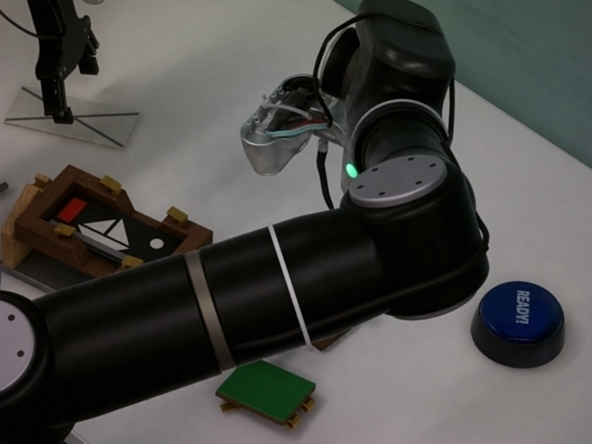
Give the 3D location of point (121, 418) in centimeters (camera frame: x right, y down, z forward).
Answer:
(-15.6, 17.5, 209.1)

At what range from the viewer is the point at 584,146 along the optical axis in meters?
2.335

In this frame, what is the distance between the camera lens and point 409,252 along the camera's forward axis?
1.525 meters

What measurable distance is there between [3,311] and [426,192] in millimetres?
285

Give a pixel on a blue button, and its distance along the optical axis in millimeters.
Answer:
(526, 311), 2154 millimeters

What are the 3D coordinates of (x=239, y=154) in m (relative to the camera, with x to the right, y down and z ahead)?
(-0.056, -0.067, 2.333)

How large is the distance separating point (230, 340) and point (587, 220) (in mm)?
842

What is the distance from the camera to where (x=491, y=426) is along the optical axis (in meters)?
2.106

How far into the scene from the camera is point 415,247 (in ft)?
4.999

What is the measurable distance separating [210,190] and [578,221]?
0.361 meters

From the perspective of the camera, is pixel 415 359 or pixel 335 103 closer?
pixel 335 103

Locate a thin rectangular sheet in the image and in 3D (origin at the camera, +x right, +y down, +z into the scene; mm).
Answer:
(104,133), at (-191, -89, 2340)

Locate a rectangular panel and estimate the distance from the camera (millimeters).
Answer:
(268, 385), 2103 millimeters

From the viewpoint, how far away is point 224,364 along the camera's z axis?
1.537m

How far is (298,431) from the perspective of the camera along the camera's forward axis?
6.860 feet

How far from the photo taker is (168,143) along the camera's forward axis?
7.674 feet

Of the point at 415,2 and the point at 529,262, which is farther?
the point at 415,2

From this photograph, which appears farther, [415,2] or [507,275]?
[415,2]

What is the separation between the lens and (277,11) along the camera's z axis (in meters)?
2.486

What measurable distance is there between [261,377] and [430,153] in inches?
21.59
